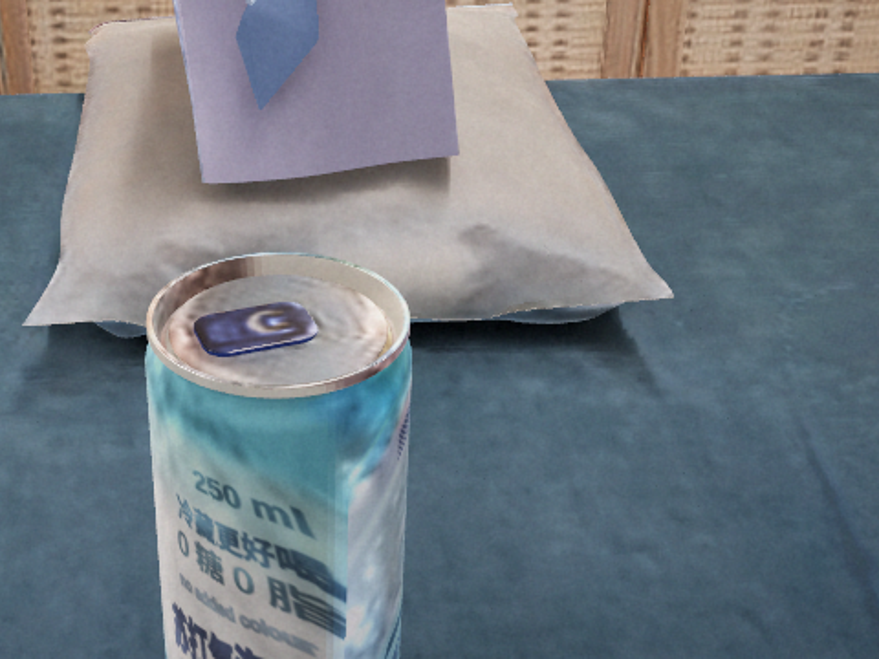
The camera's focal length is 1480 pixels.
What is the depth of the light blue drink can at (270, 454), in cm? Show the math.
True size ≈ 5.2 cm
Edges: (152, 454), (408, 454)
Size in the image = 408 - 152 = 256 px
Depth = focal length * true size / size in the image = 1480 * 5.2 / 256 = 30.1 cm
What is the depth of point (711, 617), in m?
0.439
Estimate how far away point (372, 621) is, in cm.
32.0
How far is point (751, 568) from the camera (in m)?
0.458
